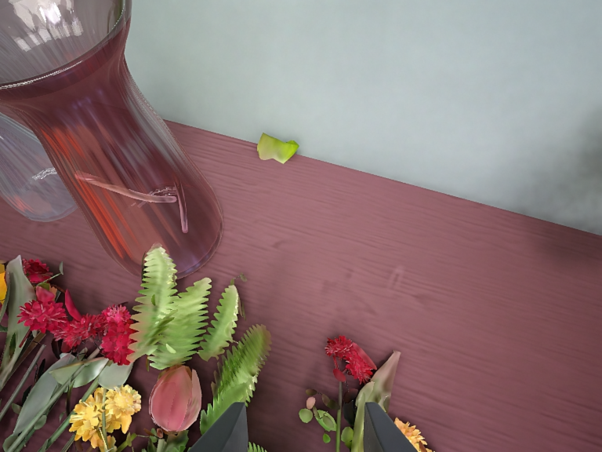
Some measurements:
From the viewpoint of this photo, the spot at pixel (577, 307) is 329 mm away.
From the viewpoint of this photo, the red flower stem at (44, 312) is 281 mm away.
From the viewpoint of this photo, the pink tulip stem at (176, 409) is 265 mm away.
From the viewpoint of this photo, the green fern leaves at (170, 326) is 304 mm away.
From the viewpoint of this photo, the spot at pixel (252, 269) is 358 mm away.
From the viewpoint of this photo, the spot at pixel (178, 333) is 308 mm away.
